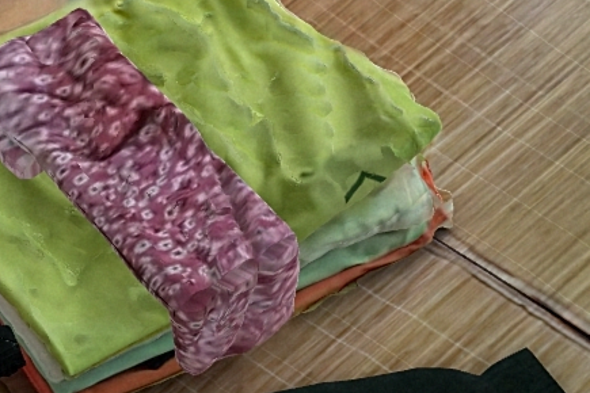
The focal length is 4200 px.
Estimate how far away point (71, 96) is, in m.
3.208
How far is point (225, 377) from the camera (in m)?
3.221
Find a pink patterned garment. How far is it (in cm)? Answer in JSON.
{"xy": [130, 179], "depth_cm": 317.1}
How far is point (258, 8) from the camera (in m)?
3.334
